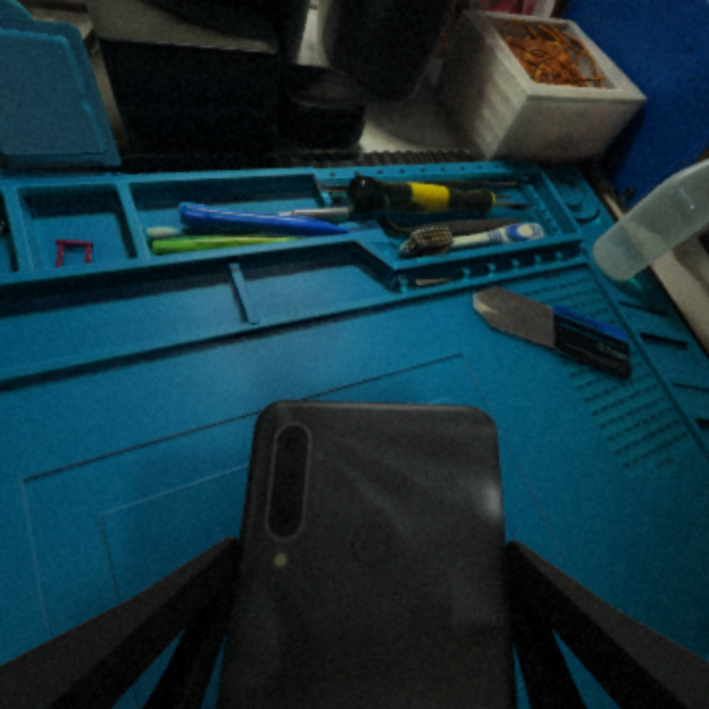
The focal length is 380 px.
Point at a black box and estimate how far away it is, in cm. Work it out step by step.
Position in the image: (163, 96)
Edge pixels: (105, 67), (279, 67)
Size in pixels = 279 − 105 = 174 px
Real size ≈ 7.6 cm
Depth = focal length × real size / size in pixels = 380 × 7.6 / 174 = 16.6 cm
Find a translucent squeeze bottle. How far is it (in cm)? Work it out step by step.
Position in the image: (640, 240)
Edge pixels: (649, 194), (687, 239)
Size in pixels = √((687 − 649)² + (239 − 194)²) = 59 px
Real size ≈ 3.6 cm
Depth = focal length × real size / size in pixels = 380 × 3.6 / 59 = 23.2 cm
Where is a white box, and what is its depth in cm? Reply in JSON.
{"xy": [535, 115], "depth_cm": 24.3}
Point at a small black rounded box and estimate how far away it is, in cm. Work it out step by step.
Position in the image: (313, 94)
Edge pixels: (320, 65), (320, 150)
Size in pixels = 150 − 65 = 85 px
Real size ≈ 4.9 cm
Depth = focal length × real size / size in pixels = 380 × 4.9 / 85 = 21.9 cm
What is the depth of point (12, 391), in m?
0.141
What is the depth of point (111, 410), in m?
0.148
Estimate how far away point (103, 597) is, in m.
0.127
